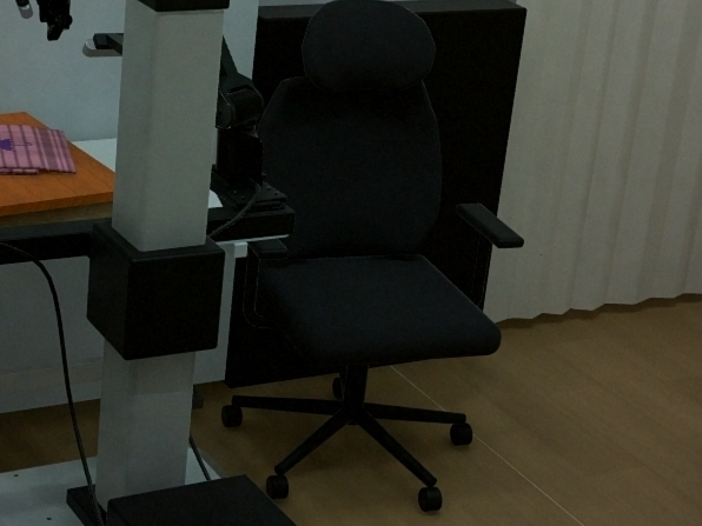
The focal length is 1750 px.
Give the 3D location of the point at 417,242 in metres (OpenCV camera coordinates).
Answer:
(0.161, -0.049, 4.266)

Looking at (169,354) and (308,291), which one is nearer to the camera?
(169,354)

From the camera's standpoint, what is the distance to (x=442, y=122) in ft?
14.872

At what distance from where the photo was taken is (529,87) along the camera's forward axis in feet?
15.583

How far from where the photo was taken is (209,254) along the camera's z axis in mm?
2830

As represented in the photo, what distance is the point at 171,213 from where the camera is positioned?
2801mm

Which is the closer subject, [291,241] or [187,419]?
[187,419]

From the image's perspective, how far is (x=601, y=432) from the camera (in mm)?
4534

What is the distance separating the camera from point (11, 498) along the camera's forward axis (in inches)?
122.55

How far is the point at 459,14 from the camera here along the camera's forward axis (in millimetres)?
4431

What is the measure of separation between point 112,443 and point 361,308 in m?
1.116

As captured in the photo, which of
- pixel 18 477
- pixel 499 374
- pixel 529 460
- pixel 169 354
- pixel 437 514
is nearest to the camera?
pixel 169 354

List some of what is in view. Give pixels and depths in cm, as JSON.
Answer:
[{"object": "chair", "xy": [378, 194], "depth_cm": 424.1}]

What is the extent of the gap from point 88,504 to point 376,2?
1.539 meters

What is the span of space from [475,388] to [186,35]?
2.189 m

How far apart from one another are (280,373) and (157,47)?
79.13 inches

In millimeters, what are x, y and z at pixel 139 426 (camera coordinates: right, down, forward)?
(-354, 274, 2928)

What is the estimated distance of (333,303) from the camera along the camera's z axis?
4005mm
